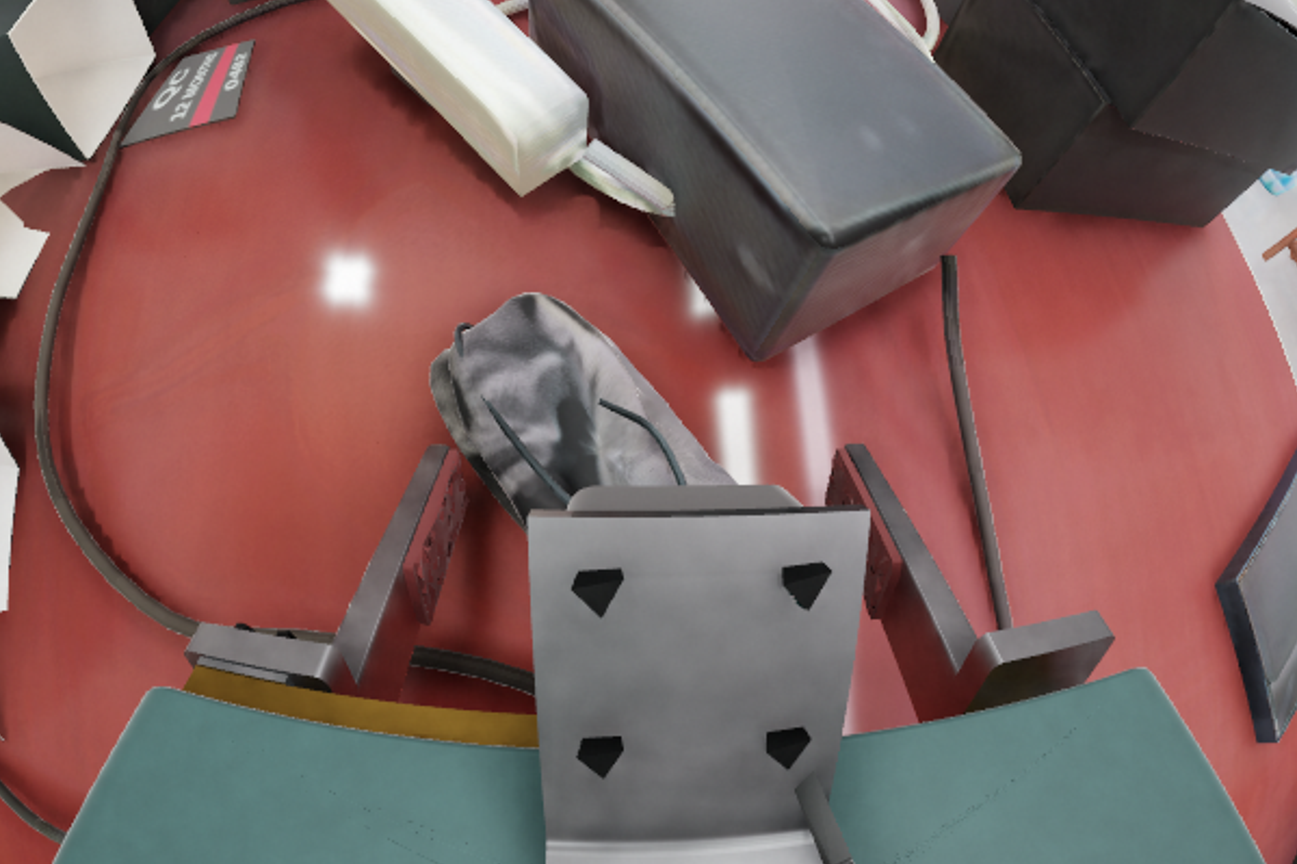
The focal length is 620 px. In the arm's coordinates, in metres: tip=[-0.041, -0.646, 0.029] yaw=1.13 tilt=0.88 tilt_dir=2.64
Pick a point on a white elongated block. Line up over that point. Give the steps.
White elongated block: pixel (460, 48)
Going straight down, the gripper lands at: (635, 504)
Gap right in the image ≈ -0.057 m
Gap up in the image ≈ 0.120 m
Image right, in the arm's axes = (cos(yaw), sin(yaw)) = (cos(1.13), sin(1.13)) = (0.427, 0.904)
Image up, in the arm's axes = (-sin(yaw), cos(yaw)) = (-0.904, 0.427)
Move = gap right · image right + gap up · image up = -0.057 · (0.427, 0.904) + 0.120 · (-0.904, 0.427) = (-0.133, 0.000) m
New position = tip + move = (-0.041, -0.646) + (-0.133, 0.000) = (-0.174, -0.646) m
Length of the move = √((-0.133)² + 0.000²) = 0.133 m
Already lined up (within 0.02 m)? 0.133 ≥ 0.02, so no
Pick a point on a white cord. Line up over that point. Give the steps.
White cord: pixel (932, 14)
Going straight down, the gripper lands at: (635, 504)
Gap right in the image ≈ 0.158 m
Gap up in the image ≈ 0.244 m
Image right, in the arm's axes = (cos(yaw), sin(yaw)) = (cos(1.13), sin(1.13)) = (0.427, 0.904)
Image up, in the arm's axes = (-sin(yaw), cos(yaw)) = (-0.904, 0.427)
Move = gap right · image right + gap up · image up = 0.158 · (0.427, 0.904) + 0.244 · (-0.904, 0.427) = (-0.153, 0.247) m
New position = tip + move = (-0.041, -0.646) + (-0.153, 0.247) = (-0.194, -0.399) m
Length of the move = √((-0.153)² + 0.247²) = 0.291 m
Already lined up (within 0.02 m)? 0.291 ≥ 0.02, so no
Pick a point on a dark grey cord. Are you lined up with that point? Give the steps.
Dark grey cord: pixel (40, 386)
Going straight down, the gripper lands at: (635, 504)
Gap right in the image ≈ -0.209 m
Gap up in the image ≈ 0.021 m
Image right, in the arm's axes = (cos(yaw), sin(yaw)) = (cos(1.13), sin(1.13)) = (0.427, 0.904)
Image up, in the arm's axes = (-sin(yaw), cos(yaw)) = (-0.904, 0.427)
Move = gap right · image right + gap up · image up = -0.209 · (0.427, 0.904) + 0.021 · (-0.904, 0.427) = (-0.108, -0.180) m
New position = tip + move = (-0.041, -0.646) + (-0.108, -0.180) = (-0.149, -0.826) m
Length of the move = √((-0.108)² + (-0.180)²) = 0.210 m
Lined up (within 0.02 m)? 0.210 ≥ 0.02, so no
